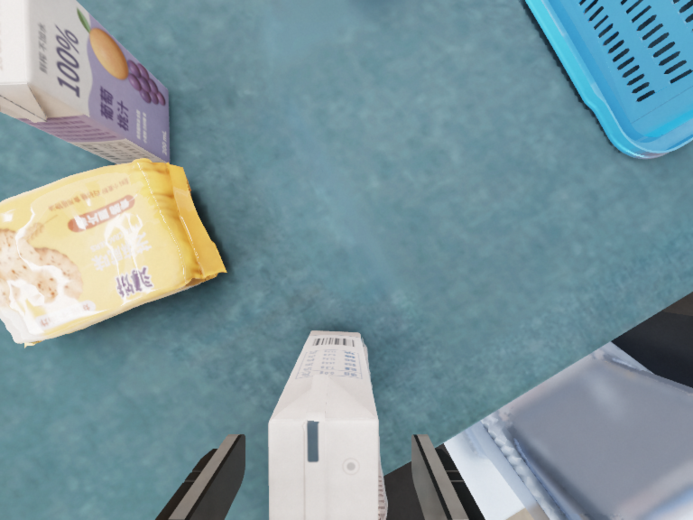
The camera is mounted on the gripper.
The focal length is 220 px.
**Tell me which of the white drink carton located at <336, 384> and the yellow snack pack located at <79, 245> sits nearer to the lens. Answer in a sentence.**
Between the yellow snack pack located at <79, 245> and the white drink carton located at <336, 384>, the nearer to the camera turns out to be the white drink carton.

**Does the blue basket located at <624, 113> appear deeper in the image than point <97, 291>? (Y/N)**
Y.

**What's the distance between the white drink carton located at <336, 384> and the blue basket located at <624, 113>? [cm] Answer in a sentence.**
The distance from the white drink carton located at <336, 384> to the blue basket located at <624, 113> is 31.0 cm.

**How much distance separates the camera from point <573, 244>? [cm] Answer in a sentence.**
The camera sees point <573, 244> at a depth of 19.1 cm.

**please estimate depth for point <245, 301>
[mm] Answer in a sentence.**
Looking through the camera, point <245, 301> is about 188 mm away.

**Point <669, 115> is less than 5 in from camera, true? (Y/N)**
N.

